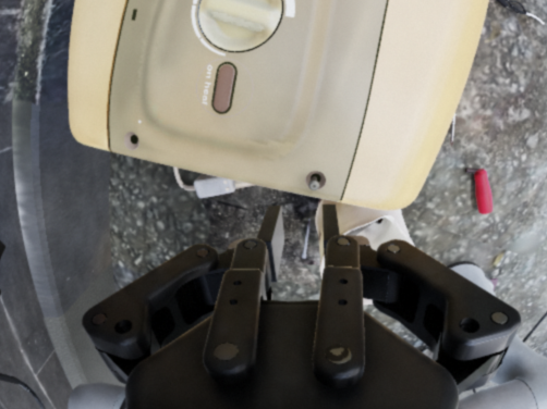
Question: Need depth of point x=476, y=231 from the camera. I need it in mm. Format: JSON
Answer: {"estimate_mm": 580}

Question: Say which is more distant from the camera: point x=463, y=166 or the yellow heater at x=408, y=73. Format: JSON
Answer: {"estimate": "point x=463, y=166"}

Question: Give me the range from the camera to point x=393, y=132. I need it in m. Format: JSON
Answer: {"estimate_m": 0.197}

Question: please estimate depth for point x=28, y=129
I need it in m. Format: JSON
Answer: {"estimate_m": 0.374}

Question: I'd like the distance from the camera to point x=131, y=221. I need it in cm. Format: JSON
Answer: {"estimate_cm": 67.3}

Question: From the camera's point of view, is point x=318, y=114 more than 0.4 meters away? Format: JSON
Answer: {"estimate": false}

